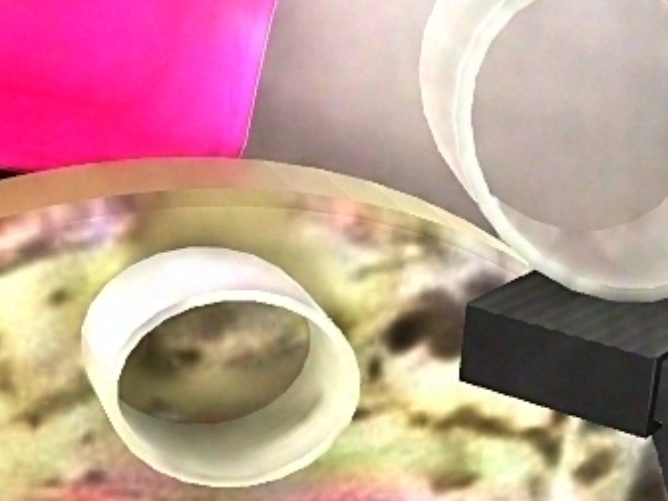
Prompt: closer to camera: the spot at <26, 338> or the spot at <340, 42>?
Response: In this photo, of the spot at <26, 338> and the spot at <340, 42>, the one closer to the camera is the spot at <26, 338>.

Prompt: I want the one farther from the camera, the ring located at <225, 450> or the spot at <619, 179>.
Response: Of the ring located at <225, 450> and the spot at <619, 179>, the one farther from the camera is the spot at <619, 179>.

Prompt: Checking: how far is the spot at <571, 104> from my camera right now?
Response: In camera coordinates, the spot at <571, 104> has a depth of 311 mm.

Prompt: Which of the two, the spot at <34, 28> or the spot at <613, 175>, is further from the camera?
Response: Of the pair the spot at <34, 28> and the spot at <613, 175>, the one farther out is the spot at <613, 175>.

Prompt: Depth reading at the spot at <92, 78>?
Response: The range from the camera to the spot at <92, 78> is 281 mm.

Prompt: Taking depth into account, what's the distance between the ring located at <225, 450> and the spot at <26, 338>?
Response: The vector from the ring located at <225, 450> to the spot at <26, 338> has a length of 31 mm.

